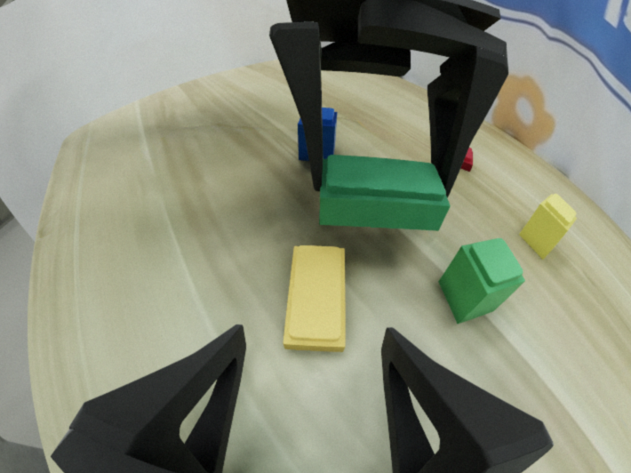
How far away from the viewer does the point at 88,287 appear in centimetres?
15.8

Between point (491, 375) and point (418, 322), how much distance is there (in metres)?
0.06

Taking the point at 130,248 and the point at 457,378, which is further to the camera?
the point at 130,248

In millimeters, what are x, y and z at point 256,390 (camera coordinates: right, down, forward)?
(-30, 79, 125)

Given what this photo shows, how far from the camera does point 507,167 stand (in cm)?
26.5

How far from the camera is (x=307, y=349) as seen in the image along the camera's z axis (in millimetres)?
138

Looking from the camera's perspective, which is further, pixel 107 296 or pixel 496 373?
pixel 107 296

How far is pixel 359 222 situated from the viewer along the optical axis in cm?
13.7

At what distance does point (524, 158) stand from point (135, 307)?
1.450ft

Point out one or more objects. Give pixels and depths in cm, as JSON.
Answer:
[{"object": "dark green long brick", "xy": [363, 195], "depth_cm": 12.6}, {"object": "yellow square brick", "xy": [548, 220], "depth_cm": 16.5}, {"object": "green square brick", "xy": [487, 267], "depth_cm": 12.4}, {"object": "yellow long flat block", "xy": [324, 316], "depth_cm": 13.9}]

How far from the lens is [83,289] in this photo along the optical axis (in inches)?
6.16

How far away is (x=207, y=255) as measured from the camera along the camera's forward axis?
180 millimetres

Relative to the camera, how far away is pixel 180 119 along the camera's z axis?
32.4 centimetres

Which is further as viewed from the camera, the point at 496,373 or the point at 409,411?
the point at 496,373

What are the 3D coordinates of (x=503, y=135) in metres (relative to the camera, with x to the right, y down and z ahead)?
(0.272, -0.149, 0.322)

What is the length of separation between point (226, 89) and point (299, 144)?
25.6 centimetres

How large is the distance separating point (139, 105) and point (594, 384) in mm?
673

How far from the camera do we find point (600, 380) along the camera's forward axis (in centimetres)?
10.6
